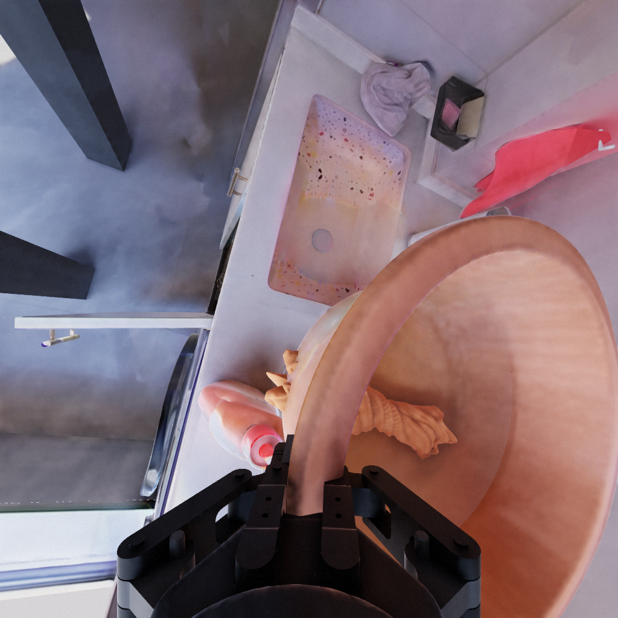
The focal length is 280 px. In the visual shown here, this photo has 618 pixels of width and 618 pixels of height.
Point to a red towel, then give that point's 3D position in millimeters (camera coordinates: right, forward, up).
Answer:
(525, 160), at (447, 574, 306)

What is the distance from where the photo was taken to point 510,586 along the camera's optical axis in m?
0.232

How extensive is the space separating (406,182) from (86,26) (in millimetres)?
937

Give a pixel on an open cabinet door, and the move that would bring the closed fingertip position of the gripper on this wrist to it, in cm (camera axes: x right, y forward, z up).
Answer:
(133,323), offset (-33.6, 35.8, 6.7)

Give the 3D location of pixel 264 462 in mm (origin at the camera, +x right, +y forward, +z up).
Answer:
(-60, 374, -206)

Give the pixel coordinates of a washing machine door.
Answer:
(162, 438)

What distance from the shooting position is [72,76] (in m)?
0.750

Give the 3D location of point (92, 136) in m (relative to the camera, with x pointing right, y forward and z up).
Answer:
(-0.795, 1.024, 0.635)

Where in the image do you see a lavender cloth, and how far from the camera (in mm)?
(397, 90), 624 mm

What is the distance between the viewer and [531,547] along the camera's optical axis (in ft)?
0.819

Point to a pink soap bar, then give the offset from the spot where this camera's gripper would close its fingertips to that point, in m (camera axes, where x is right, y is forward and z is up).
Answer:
[447, 117], offset (0.315, 0.445, 0.523)

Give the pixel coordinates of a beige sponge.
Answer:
(474,111)

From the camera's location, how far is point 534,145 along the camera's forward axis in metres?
0.550

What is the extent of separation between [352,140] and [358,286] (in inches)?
15.52

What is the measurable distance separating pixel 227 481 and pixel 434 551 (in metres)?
0.090

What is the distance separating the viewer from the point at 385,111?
25.24 inches

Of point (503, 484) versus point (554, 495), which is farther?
point (503, 484)

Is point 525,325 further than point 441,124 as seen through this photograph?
No

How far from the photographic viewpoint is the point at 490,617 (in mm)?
214

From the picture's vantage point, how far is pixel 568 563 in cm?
23.1

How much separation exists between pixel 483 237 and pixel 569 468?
0.259 meters

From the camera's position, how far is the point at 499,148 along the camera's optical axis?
1.953 feet

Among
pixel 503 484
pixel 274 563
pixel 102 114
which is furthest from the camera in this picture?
pixel 102 114
